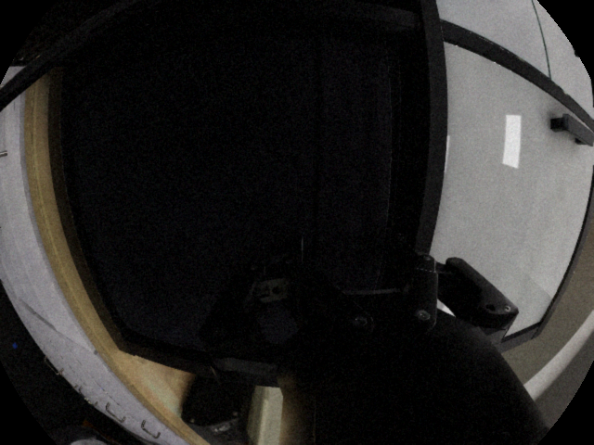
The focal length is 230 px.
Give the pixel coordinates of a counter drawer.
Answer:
(54, 303)

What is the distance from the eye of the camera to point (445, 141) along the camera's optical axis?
12.6cm

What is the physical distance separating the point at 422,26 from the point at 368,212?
0.494ft

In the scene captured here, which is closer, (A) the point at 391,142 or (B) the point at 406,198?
(A) the point at 391,142

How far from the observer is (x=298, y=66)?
131mm

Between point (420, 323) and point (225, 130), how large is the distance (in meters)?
0.16

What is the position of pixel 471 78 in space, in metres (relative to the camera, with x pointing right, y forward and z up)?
(0.133, 0.109, 0.110)

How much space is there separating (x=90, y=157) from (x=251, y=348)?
237mm

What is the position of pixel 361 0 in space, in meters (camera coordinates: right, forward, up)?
(0.050, 0.108, 0.171)

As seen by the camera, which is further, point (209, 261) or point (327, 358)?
point (209, 261)

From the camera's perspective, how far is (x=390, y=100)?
135 millimetres

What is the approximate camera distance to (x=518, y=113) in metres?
0.11

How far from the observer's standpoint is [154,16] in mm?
101

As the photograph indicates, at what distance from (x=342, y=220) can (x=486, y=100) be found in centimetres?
15.7

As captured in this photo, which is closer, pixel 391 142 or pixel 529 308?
pixel 391 142

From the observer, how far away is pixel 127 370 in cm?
25.3

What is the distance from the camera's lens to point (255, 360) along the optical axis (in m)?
0.07

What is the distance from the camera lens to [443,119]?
0.396 feet
